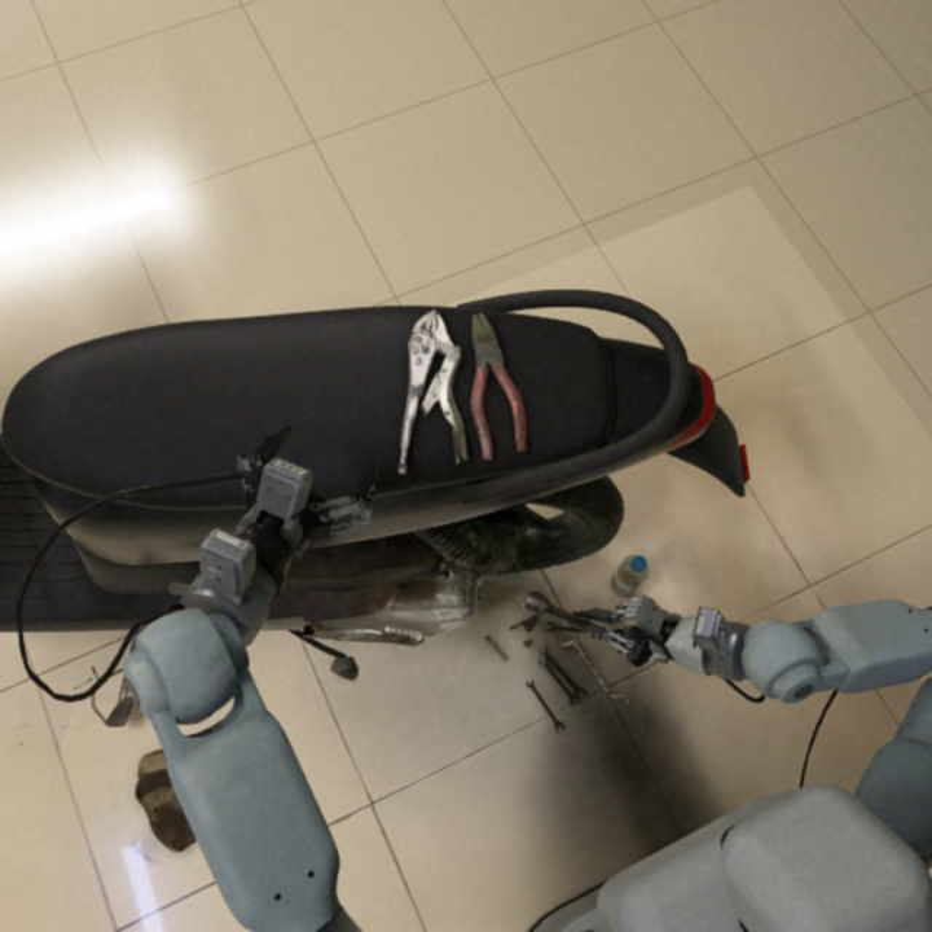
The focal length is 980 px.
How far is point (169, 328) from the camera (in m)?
1.35
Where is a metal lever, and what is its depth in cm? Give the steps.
Pixel: (342, 634)
Endpoints: (303, 628), (423, 637)
Size in pixels = √((423 − 303)² + (637 − 628)²) = 120 px
Actual size ≈ 20.9 cm
Depth = focal length × actual size / size in pixels = 980 × 20.9 / 120 = 170.7 cm
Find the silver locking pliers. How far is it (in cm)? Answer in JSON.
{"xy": [441, 388], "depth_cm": 123.3}
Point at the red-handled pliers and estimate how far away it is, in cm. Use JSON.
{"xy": [484, 337], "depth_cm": 125.5}
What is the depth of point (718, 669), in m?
1.24
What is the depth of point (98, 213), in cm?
233.6
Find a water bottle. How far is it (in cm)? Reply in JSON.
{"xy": [621, 589], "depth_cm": 196.5}
